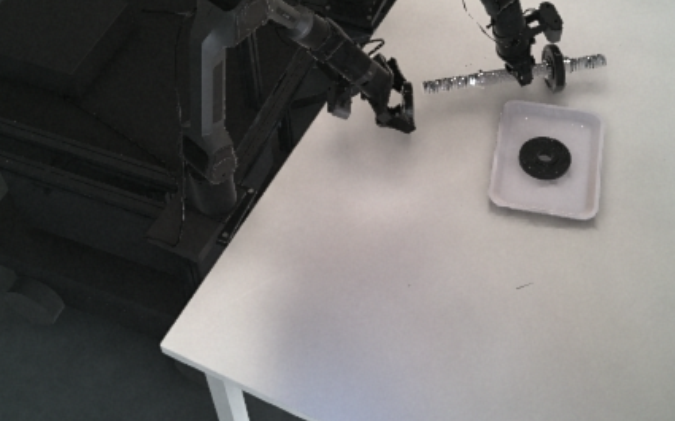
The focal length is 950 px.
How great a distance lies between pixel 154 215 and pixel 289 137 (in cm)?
75.3

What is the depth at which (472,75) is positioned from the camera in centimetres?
181.0

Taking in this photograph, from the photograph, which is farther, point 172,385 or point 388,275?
point 172,385

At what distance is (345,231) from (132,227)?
0.651 m

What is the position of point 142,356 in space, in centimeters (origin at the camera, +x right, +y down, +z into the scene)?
(-49.0, 36.6, 238.4)

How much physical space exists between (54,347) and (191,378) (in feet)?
1.232

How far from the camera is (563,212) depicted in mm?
1675

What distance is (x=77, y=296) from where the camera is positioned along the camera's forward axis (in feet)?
7.680

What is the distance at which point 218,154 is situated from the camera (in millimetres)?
1531

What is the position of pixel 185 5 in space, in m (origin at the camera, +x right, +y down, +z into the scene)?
(-0.337, -0.453, 2.072)

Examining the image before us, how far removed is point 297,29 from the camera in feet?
5.052

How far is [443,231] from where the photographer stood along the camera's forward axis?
1669 millimetres

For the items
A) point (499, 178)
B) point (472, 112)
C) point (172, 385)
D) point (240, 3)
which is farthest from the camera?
point (172, 385)

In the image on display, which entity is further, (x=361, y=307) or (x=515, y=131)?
(x=515, y=131)

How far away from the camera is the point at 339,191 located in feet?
5.671

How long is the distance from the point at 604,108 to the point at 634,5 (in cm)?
31.6

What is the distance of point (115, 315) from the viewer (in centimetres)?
233.9

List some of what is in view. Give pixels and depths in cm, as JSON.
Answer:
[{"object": "black plate", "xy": [558, 166], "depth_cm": 172.5}, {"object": "dumbbell bar", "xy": [480, 80], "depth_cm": 180.8}]
